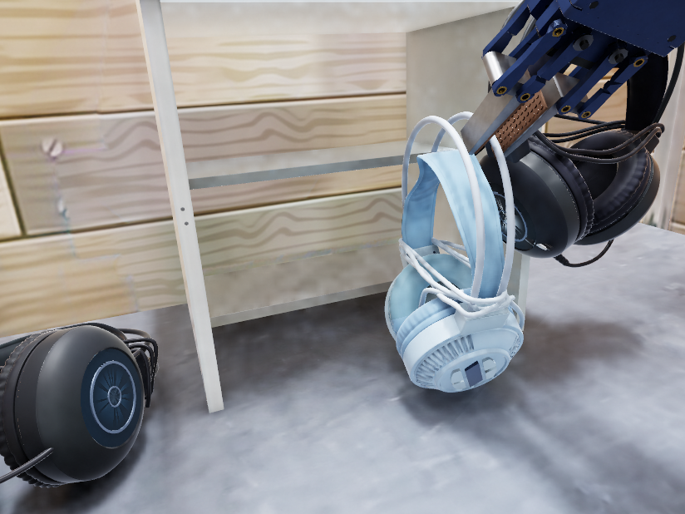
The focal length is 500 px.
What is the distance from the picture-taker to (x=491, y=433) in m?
0.377

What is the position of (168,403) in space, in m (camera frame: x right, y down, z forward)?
(-0.154, 0.131, 0.453)

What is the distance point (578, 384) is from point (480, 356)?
0.405ft

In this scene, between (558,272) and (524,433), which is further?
(558,272)

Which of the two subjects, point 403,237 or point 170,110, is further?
point 403,237

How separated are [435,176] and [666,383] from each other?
271 mm

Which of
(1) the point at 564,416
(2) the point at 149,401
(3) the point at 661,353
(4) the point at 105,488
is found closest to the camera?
(4) the point at 105,488

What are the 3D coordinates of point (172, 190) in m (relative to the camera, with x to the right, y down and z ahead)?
(-0.122, -0.047, 0.371)

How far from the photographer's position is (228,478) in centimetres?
35.8

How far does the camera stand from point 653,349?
18.54 inches

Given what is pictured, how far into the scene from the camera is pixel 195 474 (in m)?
0.365

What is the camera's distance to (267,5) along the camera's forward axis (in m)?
0.381

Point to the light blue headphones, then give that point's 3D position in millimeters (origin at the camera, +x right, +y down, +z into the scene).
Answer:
[437, 312], at (73, 43, 380)

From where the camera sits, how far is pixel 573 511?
303 mm

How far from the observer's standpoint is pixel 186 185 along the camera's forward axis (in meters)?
0.373

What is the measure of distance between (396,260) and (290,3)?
1.184 feet

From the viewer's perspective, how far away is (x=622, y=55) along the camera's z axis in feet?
0.903

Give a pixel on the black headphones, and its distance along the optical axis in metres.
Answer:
(591,180), 0.448 metres

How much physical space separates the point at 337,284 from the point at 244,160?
0.180 metres
